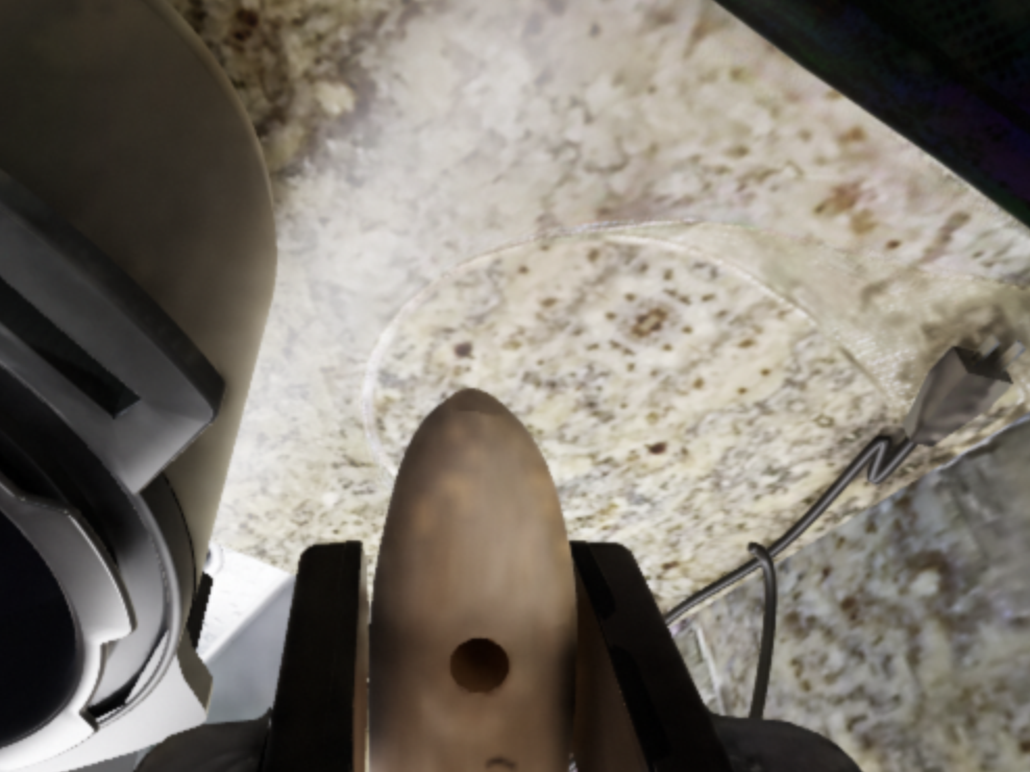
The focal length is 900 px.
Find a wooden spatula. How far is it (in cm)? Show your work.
Pixel: (445, 700)
Edge pixels: (371, 592), (574, 592)
Size in pixels = 574 - 371 = 203 px
Physical size: about 2.1 cm
Depth = focal length * physical size / size in pixels = 900 * 2.1 / 203 = 9.3 cm
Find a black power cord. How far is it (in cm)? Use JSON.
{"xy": [987, 376], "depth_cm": 38.4}
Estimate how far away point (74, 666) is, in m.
0.23
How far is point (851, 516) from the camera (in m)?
0.48
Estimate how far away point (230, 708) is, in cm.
80.8
